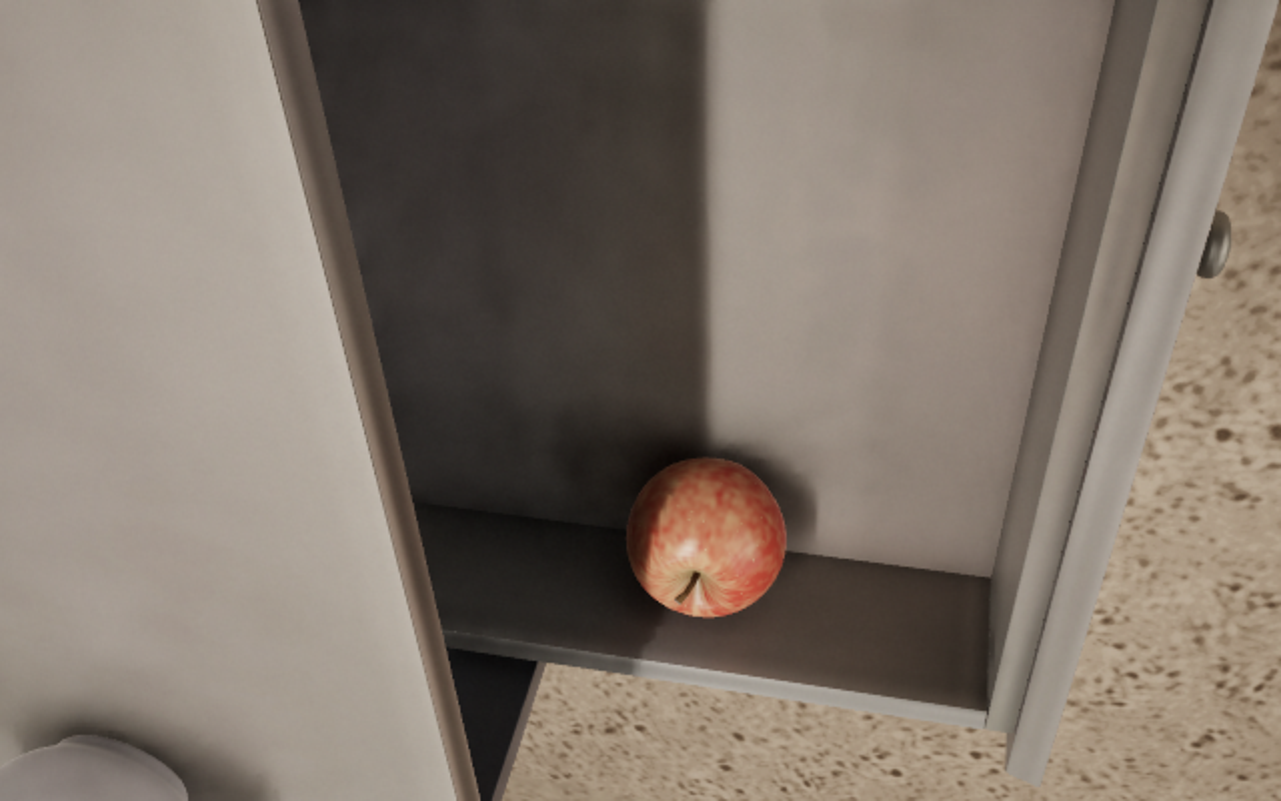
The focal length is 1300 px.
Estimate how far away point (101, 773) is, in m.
0.511
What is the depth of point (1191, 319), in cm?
122.0
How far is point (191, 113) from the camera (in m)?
0.311
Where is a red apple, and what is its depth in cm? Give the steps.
Location: (709, 563)
Edge pixels: (626, 537), (786, 537)
Apparent size = 786 - 626 = 160 px
True size ≈ 7.9 cm
Depth = focal length · true size / apparent size = 1300 · 7.9 / 160 = 64.2 cm
